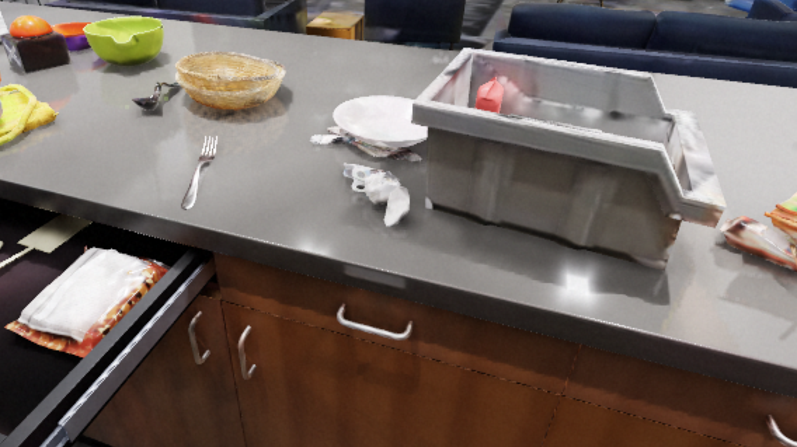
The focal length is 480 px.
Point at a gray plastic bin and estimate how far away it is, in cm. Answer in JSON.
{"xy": [552, 140], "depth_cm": 56.7}
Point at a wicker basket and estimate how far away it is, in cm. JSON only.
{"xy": [226, 69], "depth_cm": 111.4}
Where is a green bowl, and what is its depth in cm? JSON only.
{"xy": [117, 35], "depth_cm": 130.3}
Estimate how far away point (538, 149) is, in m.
0.58
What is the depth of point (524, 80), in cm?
79.2
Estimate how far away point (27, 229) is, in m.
0.85
